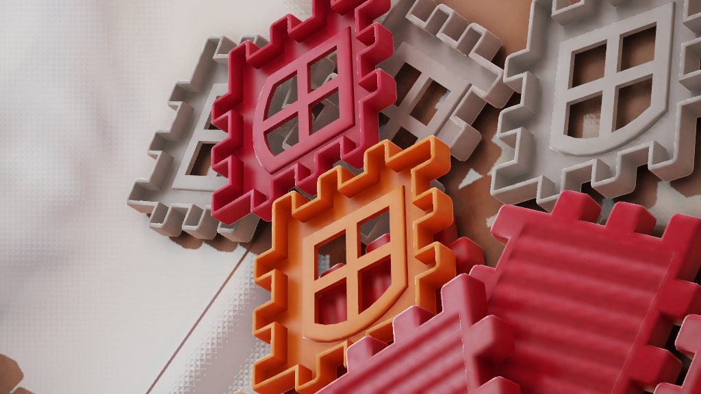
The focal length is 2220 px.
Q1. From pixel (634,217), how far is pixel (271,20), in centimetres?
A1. 15.9 centimeters

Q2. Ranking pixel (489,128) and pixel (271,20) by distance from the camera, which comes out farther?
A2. pixel (271,20)

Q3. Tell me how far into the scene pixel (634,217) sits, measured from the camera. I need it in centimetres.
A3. 43.0 centimeters

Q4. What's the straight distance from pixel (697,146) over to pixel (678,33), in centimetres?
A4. 2.8 centimeters

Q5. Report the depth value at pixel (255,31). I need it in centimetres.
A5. 56.4 centimeters

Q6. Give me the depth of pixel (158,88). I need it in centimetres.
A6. 58.3 centimeters

